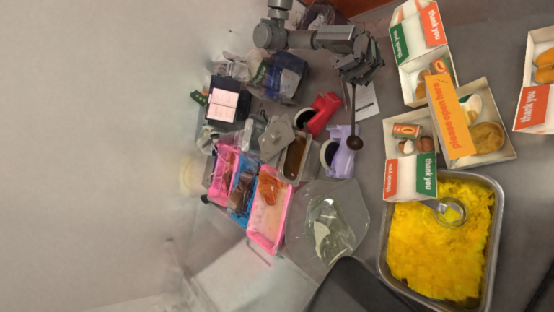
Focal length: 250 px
Guess how far the food box at (421, 37) is from the lens. Measure in centimetres.

60.3

For this photo, is the ladle at (354, 139) or point (91, 306) closer to the camera?

ladle at (354, 139)

Camera-wise, point (49, 276) or point (552, 173), which is closer?

point (552, 173)

Camera distance of point (336, 156) in centimetres?

72.9

